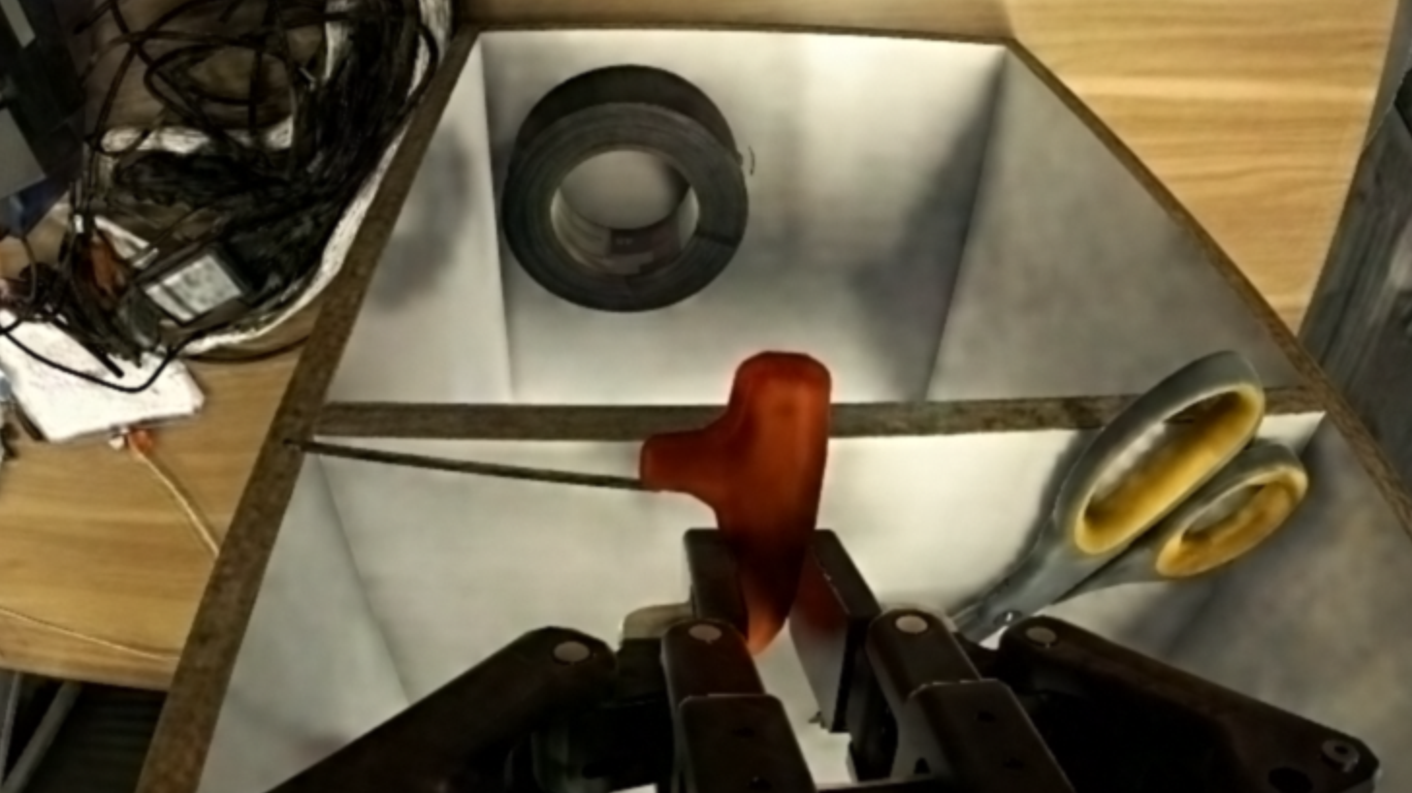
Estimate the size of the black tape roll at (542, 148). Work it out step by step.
Real span ≈ 13.5 cm
Opposite edges: (624, 64), (624, 312)
Apparent span = 312 - 64 = 248 px
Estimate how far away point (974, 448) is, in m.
0.212
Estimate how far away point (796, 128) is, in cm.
48.3
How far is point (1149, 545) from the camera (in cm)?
22.1
